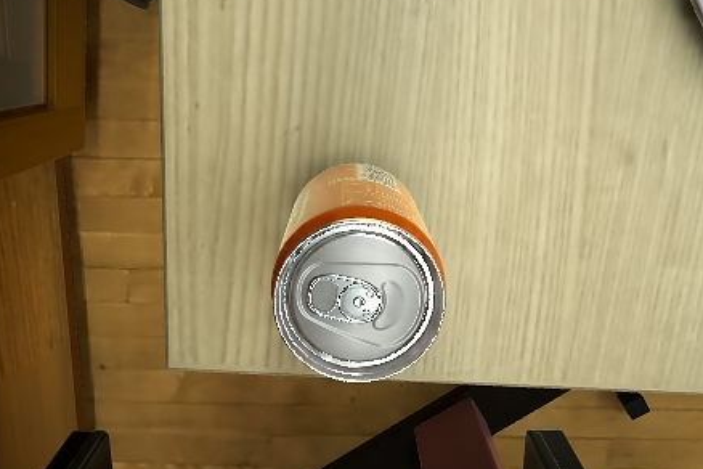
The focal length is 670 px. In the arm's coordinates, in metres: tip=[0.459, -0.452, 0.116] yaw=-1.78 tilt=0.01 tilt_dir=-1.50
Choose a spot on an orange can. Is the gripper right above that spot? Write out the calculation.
Orange can: pixel (361, 328)
Where the gripper would land: (329, 323)
Gap right in the image ≈ 0.010 m
Gap up in the image ≈ -0.002 m
Image right, in the arm's axes = (cos(yaw), sin(yaw)) = (cos(-1.78), sin(-1.78)) = (-0.208, -0.978)
Image up, in the arm's axes = (-sin(yaw), cos(yaw)) = (0.978, -0.208)
Move = gap right × image right + gap up × image up = 0.010 × (-0.208, -0.978) + (-0.002) × (0.978, -0.208) = (-0.004, -0.009) m
Goal = tip + move = (0.459, -0.452) + (-0.004, -0.009) = (0.455, -0.461) m
Length of the move = √((-0.004)² + (-0.009)²) = 0.010 m
Lined up (within 0.02 m)? 0.010 < 0.02, so yes
